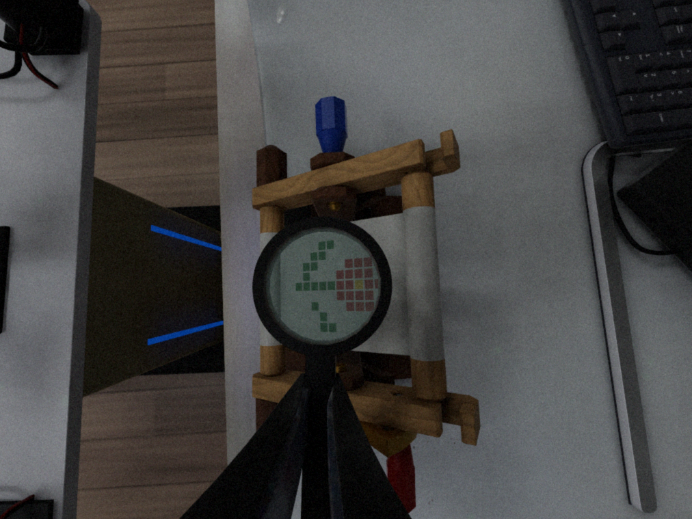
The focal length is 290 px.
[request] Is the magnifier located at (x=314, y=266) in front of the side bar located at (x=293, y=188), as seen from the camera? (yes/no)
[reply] yes
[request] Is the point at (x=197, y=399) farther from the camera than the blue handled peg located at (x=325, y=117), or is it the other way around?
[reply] The point at (x=197, y=399) is farther.
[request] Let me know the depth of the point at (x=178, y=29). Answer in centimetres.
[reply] Close to 119.2 cm.
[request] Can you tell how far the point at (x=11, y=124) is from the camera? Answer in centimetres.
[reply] The point at (x=11, y=124) sits about 34.4 cm away.
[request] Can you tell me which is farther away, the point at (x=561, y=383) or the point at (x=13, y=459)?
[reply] That's the point at (x=13, y=459).
